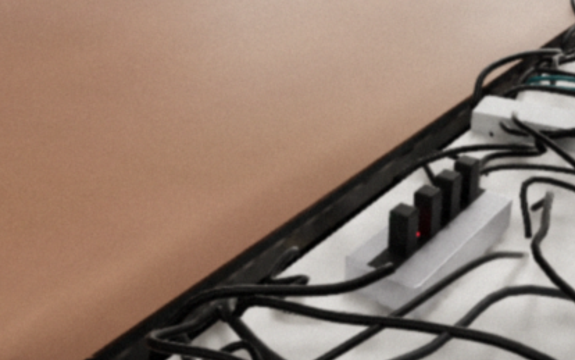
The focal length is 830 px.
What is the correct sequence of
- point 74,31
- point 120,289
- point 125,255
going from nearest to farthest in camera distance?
point 120,289 → point 125,255 → point 74,31

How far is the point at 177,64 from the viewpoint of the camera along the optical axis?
0.664 meters

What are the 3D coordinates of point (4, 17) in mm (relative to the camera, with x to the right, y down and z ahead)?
(-255, -148, 778)

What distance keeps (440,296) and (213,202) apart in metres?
0.143

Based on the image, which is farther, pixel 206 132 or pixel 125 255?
pixel 206 132

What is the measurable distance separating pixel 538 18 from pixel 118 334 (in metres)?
0.561

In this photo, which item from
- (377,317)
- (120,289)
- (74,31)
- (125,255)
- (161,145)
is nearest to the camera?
(377,317)

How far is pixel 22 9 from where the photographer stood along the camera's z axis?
2.632 ft

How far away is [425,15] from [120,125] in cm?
35.1

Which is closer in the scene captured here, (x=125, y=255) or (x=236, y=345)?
(x=236, y=345)

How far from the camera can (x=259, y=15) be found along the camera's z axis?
2.566 ft

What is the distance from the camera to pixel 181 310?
36.1 cm

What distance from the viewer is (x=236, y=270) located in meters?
0.458

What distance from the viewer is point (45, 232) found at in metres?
0.441

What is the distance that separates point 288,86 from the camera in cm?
62.0

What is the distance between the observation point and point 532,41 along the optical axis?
0.714 m

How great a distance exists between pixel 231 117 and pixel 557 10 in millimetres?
404

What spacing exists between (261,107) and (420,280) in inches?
9.67

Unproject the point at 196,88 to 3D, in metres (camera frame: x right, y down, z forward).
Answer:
(-0.067, -0.068, 0.619)

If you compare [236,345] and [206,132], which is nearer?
[236,345]

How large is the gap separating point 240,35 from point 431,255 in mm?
392

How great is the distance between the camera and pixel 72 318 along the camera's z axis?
37.5 cm

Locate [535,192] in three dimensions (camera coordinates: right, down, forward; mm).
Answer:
(147, 8, 480)
